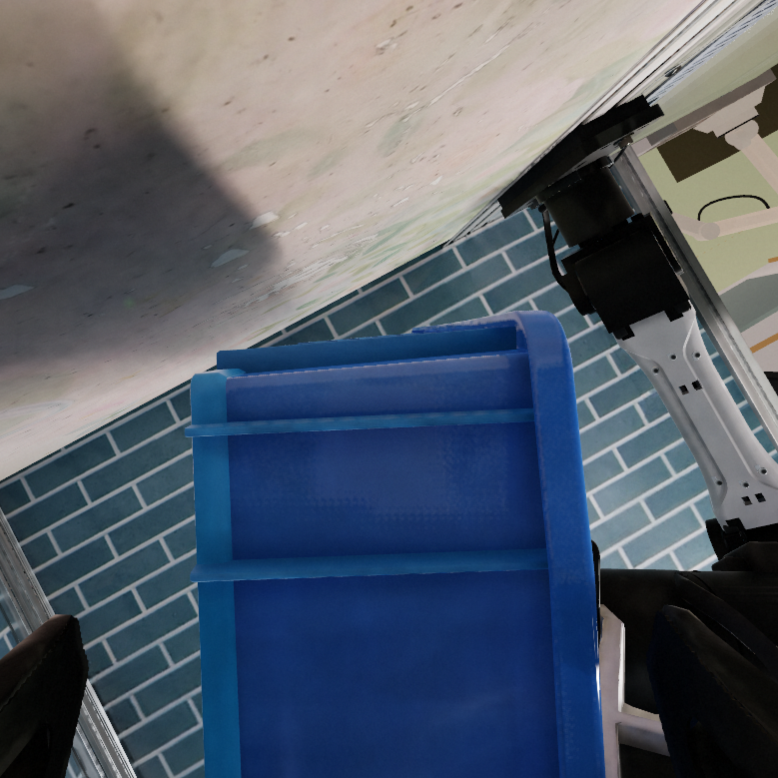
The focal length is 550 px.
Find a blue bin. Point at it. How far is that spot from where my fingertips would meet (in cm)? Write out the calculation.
Where the fingertips would meet: at (363, 637), depth ~ 9.2 cm
Blue bin: at (414, 452), depth ~ 8.9 cm
Ahead = object depth - fingertip depth = 8.9 - 9.2 = -0.3 cm
Right of the fingertips ~ 0.8 cm
Down from the fingertips ~ -3.1 cm
Straight-line distance = sqrt(ahead**2 + right**2 + down**2) = sqrt((-0.3)**2 + 0.8**2 + (-3.1)**2) = 3.2 cm
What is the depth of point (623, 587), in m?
0.219
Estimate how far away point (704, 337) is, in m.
0.827
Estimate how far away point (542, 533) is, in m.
0.088
